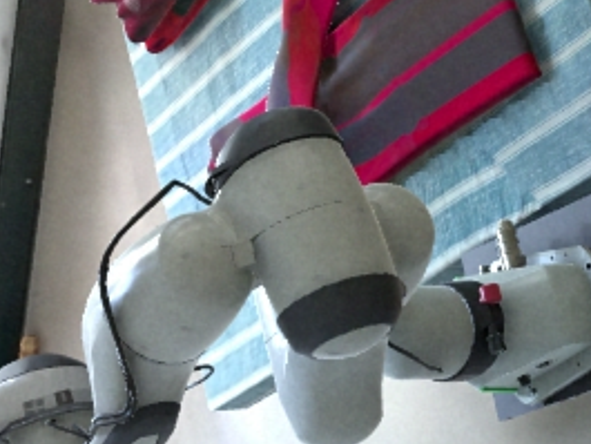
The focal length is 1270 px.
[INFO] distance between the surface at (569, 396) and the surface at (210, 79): 92cm.
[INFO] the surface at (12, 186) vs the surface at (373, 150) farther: The surface at (12, 186).
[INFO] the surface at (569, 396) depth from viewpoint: 153cm.
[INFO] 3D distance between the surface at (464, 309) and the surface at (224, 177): 49cm.
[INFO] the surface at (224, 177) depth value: 105cm.
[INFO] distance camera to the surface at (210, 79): 216cm.
